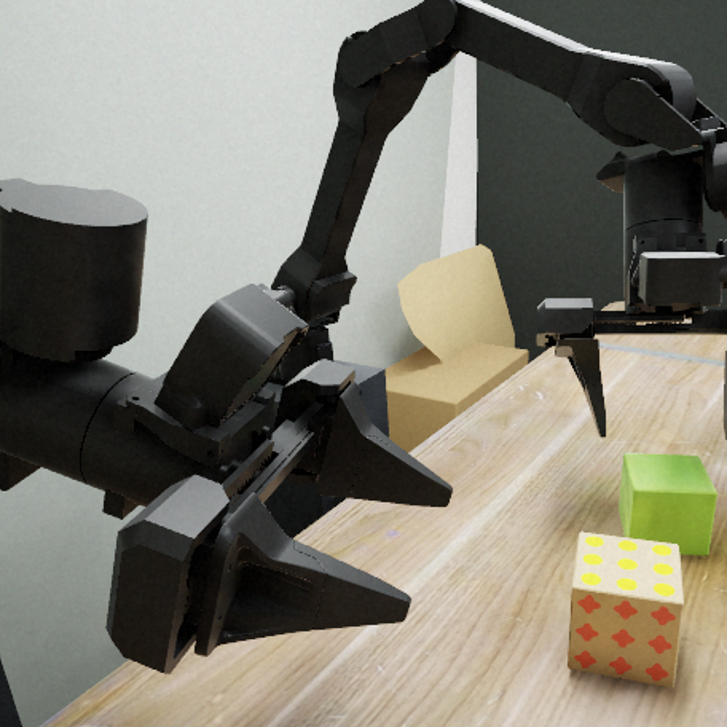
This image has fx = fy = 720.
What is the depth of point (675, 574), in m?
0.395
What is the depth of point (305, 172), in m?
1.684
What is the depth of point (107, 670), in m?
1.425
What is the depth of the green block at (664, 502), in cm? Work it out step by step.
Actual size ≈ 6.9 cm
Edges: (620, 498), (715, 507)
Size in the image = √((715 - 620)² + (507 - 498)²) = 95 px
Depth = focal length × actual size / size in the image = 720 × 6.9 / 95 = 52.3 cm
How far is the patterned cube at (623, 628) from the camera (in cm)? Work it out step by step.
Actual size ≈ 7.7 cm
Edges: (617, 677), (635, 539)
Size in the image = √((635 - 617)² + (677 - 539)²) = 139 px
Depth = focal length × actual size / size in the image = 720 × 7.7 / 139 = 39.9 cm
